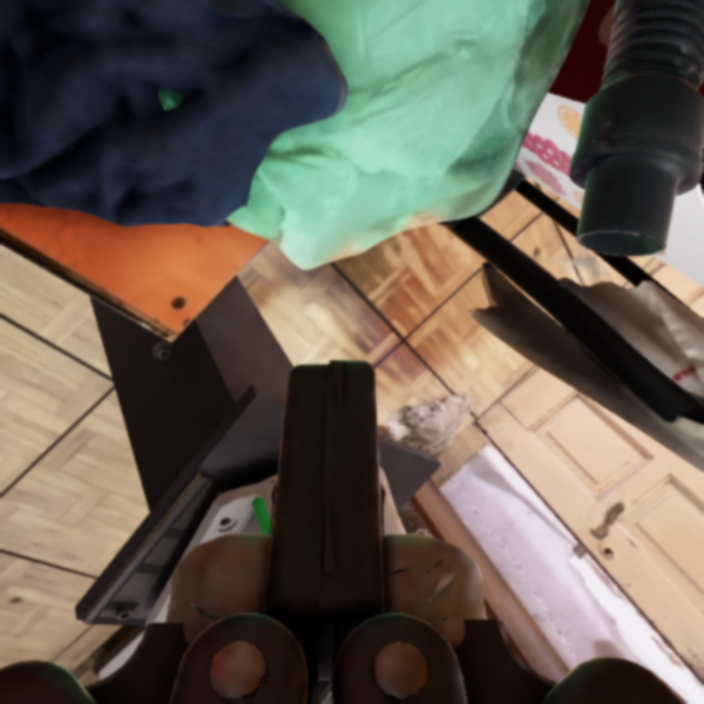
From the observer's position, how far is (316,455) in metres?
0.078

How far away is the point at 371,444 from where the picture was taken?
7.9 centimetres

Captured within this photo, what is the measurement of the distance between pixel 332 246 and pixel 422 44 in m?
0.117

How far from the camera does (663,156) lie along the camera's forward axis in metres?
0.262

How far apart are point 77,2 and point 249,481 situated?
0.324 m

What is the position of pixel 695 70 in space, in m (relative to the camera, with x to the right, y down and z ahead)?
(0.152, -0.125, 0.276)

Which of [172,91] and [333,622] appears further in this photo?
[172,91]

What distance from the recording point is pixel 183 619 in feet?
0.219

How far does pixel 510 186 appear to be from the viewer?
2.266 ft

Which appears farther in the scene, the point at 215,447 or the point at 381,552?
the point at 215,447

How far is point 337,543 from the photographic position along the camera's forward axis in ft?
0.226

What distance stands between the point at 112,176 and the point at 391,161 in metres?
0.151

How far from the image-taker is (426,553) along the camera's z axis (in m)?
0.070

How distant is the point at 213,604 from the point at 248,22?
25.2cm

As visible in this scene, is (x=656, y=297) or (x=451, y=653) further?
(x=656, y=297)

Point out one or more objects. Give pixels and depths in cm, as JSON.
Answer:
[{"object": "chair", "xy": [652, 396], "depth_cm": 53.7}]

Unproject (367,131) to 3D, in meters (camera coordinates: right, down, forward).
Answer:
(0.008, -0.117, 0.329)

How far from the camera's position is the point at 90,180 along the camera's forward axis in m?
0.264
